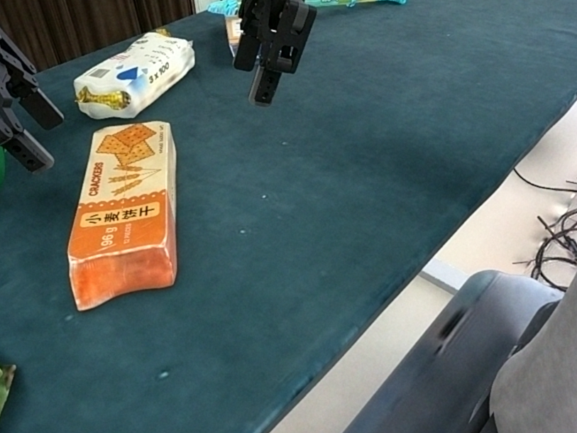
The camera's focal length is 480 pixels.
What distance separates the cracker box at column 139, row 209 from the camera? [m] approximately 0.456 m
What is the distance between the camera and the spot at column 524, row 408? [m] approximately 0.296 m
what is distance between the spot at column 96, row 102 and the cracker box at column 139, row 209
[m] approximately 0.259 m
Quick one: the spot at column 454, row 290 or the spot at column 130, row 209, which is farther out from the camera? the spot at column 454, row 290
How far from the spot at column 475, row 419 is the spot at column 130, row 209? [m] approximately 0.337 m
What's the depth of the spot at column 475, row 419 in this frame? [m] approximately 0.345 m
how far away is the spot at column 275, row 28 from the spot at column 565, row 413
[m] approximately 0.356 m
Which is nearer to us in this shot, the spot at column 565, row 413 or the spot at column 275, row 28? the spot at column 565, row 413
